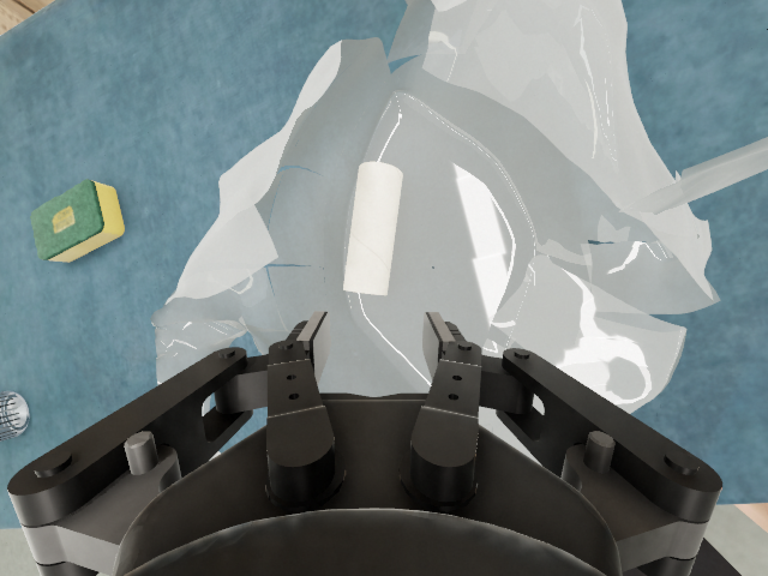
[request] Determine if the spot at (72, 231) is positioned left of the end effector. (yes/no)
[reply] Yes.
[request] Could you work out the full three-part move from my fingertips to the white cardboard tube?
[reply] Right 0.5 cm, then up 5.0 cm, then forward 12.1 cm.
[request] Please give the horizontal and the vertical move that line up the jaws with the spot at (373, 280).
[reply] Left 0.3 cm, then up 0.1 cm.
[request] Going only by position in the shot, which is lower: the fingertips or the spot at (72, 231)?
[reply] The fingertips.
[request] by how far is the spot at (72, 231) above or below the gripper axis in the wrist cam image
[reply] Up 3.0 cm.
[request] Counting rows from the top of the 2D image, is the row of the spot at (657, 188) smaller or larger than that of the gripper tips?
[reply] Smaller.
